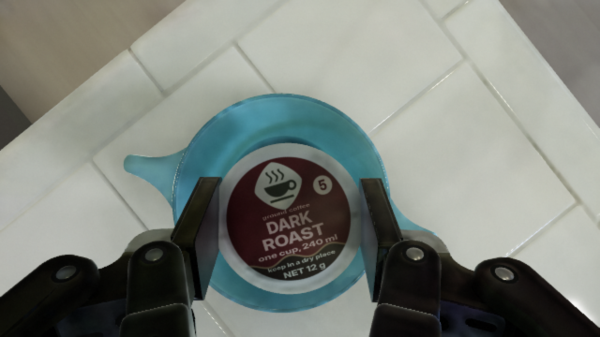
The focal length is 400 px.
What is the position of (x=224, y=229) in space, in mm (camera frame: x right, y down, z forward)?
(-25, 20, 132)

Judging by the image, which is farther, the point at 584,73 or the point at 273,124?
the point at 584,73

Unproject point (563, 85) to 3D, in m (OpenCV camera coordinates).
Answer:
(0.162, -0.051, 0.246)

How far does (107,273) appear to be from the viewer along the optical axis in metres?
0.097

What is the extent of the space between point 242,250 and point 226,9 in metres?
0.164

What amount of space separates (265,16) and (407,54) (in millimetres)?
89

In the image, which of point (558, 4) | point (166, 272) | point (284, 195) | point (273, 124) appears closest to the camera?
point (166, 272)

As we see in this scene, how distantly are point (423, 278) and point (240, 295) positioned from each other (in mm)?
113

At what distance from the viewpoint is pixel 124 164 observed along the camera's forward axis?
0.177 m

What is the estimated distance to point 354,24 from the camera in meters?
0.242

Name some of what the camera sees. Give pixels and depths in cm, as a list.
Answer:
- coffee pod (304, 204): 13.1 cm

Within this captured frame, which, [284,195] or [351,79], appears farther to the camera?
[351,79]

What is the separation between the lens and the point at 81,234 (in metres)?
0.240

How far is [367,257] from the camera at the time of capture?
0.397ft

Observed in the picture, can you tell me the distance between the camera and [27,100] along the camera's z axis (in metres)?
1.160

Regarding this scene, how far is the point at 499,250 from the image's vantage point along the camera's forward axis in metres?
0.244

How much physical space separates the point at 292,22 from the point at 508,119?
0.472 feet

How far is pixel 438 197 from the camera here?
243 mm
